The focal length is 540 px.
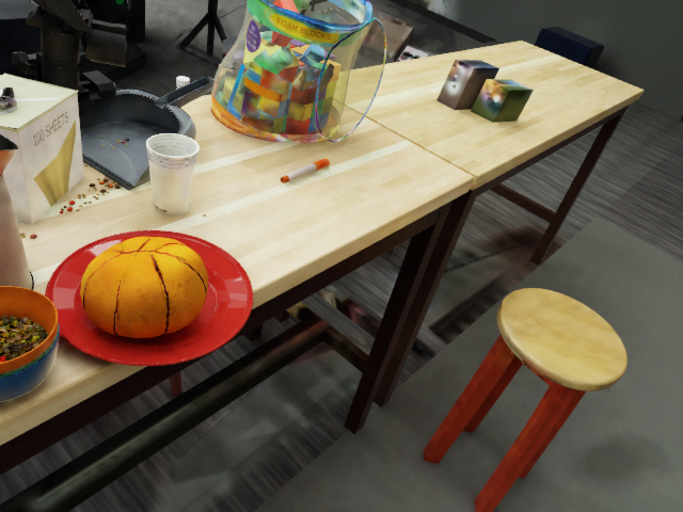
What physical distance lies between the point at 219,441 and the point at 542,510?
3.451 feet

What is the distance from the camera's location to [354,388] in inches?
76.65

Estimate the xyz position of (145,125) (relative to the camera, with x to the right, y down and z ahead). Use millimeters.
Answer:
(-403, -269, 1115)

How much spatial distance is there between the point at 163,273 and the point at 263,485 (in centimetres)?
116.5

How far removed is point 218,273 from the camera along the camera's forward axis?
31.02 inches

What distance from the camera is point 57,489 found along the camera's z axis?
1.159m

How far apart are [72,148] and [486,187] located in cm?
100.1

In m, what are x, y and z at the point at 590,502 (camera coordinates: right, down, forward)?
(0.826, 0.819, 1.798)

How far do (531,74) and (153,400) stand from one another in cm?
182.8

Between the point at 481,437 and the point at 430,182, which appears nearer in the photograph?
the point at 430,182

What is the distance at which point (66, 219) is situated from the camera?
0.831 meters

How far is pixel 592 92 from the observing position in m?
2.104

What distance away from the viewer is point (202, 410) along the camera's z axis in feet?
4.551

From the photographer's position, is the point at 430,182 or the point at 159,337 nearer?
the point at 159,337

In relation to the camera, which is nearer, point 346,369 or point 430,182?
point 430,182

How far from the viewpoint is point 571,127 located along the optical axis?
5.617 feet

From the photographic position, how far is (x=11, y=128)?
712mm
